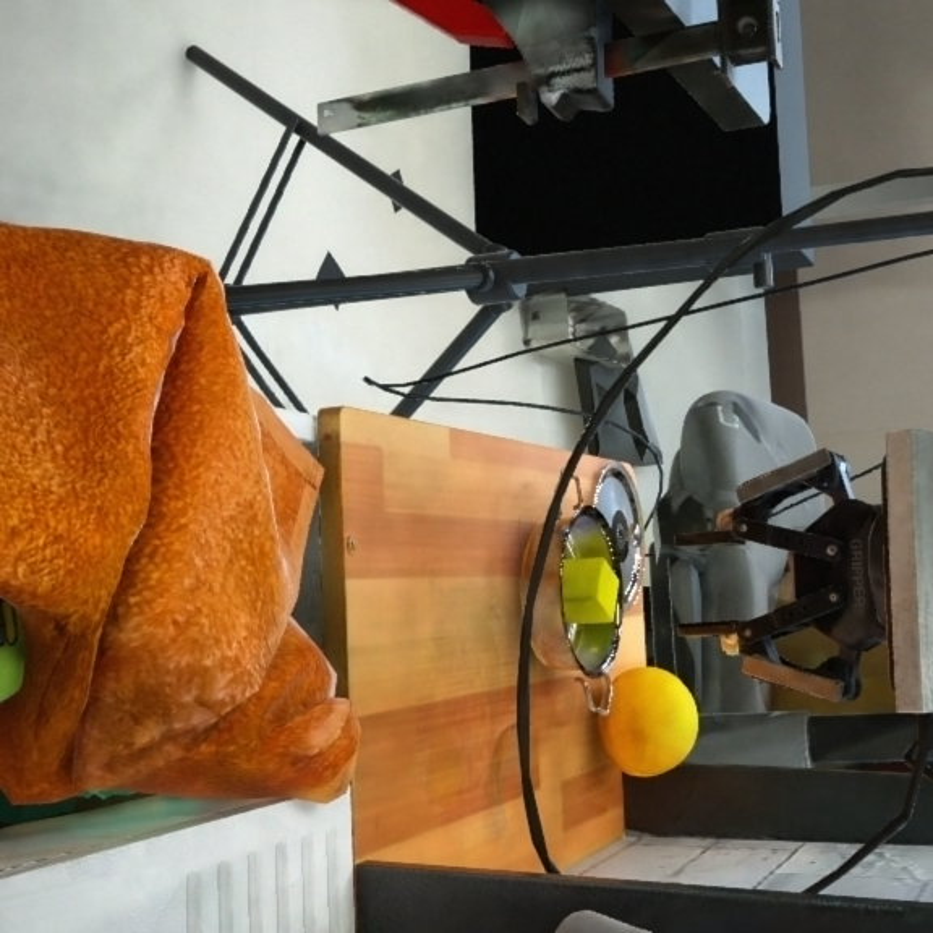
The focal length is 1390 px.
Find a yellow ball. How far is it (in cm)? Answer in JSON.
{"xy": [650, 708], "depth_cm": 84.6}
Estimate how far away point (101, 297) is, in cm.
45.7
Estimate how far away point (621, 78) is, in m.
2.062
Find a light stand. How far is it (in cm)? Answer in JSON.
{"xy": [501, 287], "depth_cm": 119.9}
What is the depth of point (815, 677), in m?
0.750
